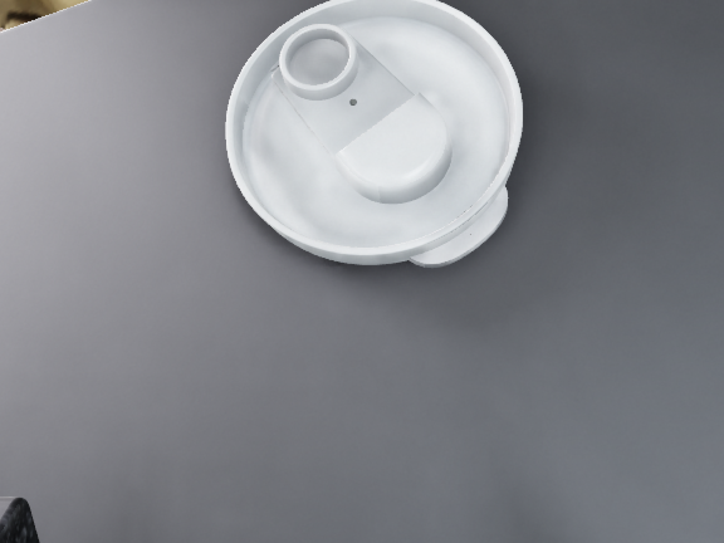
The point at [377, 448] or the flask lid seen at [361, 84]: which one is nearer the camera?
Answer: point at [377, 448]
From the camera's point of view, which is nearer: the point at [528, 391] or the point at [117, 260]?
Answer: point at [528, 391]
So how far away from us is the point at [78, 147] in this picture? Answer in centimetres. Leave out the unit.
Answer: 26.5
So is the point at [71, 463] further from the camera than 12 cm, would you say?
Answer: Yep
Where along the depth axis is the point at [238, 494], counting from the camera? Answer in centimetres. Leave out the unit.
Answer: 20.1
